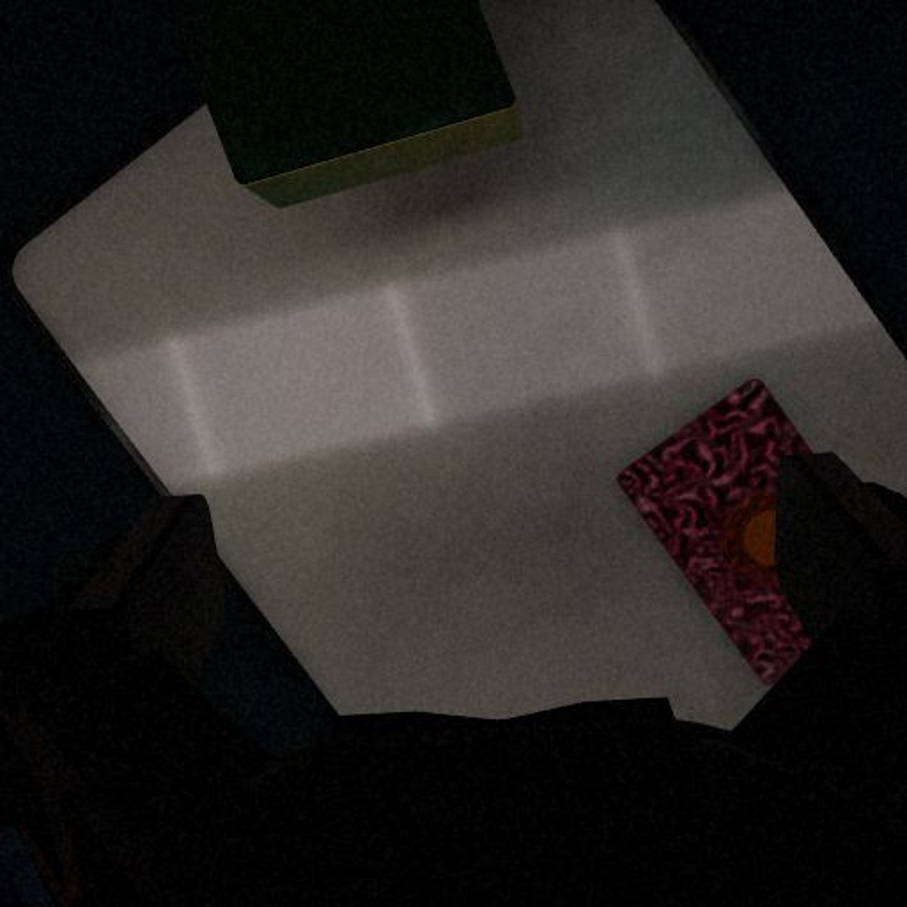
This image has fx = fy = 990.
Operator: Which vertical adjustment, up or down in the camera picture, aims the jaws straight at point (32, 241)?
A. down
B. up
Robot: B
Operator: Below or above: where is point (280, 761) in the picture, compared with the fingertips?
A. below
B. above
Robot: A
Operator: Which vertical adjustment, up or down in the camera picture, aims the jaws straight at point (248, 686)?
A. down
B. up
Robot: A
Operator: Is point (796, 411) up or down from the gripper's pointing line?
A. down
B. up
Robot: A
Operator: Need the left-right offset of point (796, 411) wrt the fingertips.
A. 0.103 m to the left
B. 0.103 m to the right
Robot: B
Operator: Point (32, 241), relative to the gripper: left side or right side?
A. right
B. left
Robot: B
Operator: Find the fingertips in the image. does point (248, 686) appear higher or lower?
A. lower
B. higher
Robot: A
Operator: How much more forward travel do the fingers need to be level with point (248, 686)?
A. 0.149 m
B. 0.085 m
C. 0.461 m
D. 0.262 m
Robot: A
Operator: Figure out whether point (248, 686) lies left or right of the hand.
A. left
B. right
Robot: A
